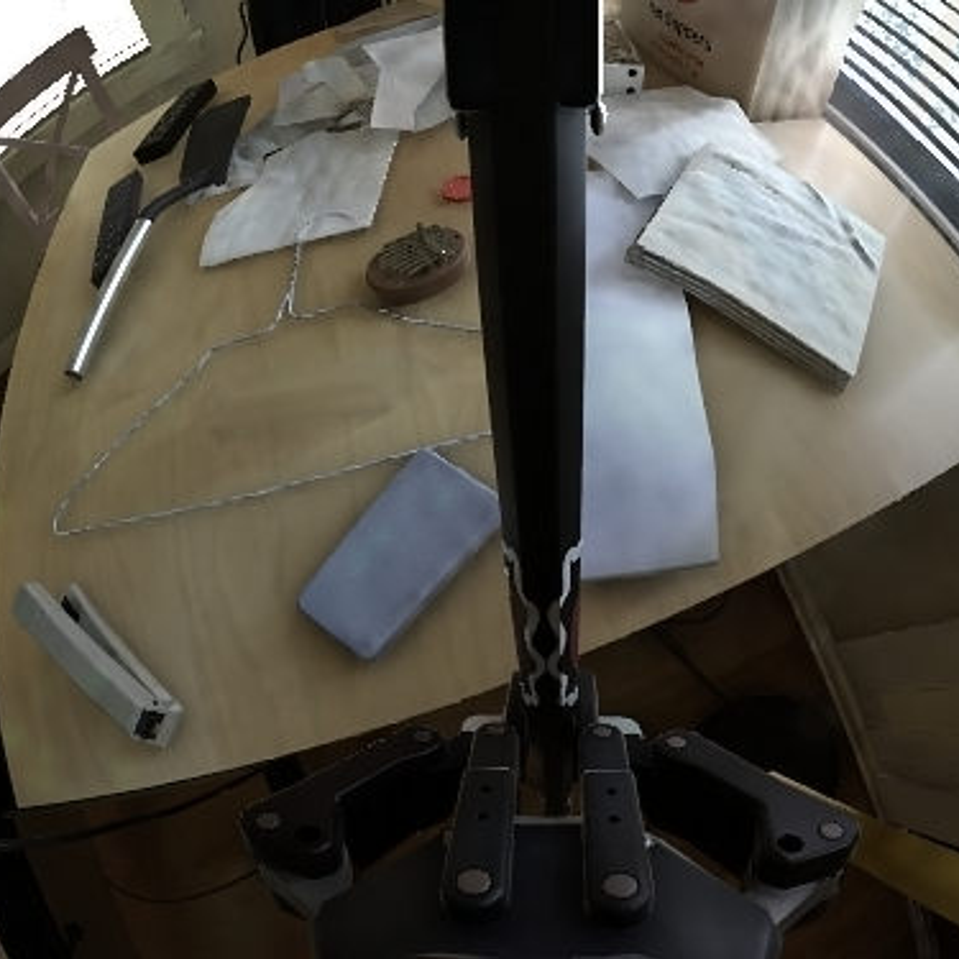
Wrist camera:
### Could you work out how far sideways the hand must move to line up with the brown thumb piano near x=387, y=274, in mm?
109 mm to the left

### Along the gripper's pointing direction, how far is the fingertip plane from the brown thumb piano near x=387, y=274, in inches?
6 in

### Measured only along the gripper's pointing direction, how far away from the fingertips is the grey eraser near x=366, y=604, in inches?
3 in

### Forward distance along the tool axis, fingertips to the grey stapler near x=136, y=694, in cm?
3 cm

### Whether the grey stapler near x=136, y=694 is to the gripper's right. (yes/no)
No

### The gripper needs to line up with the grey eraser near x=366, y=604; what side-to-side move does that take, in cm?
9 cm to the left

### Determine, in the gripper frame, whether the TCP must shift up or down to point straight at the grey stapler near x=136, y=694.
Down

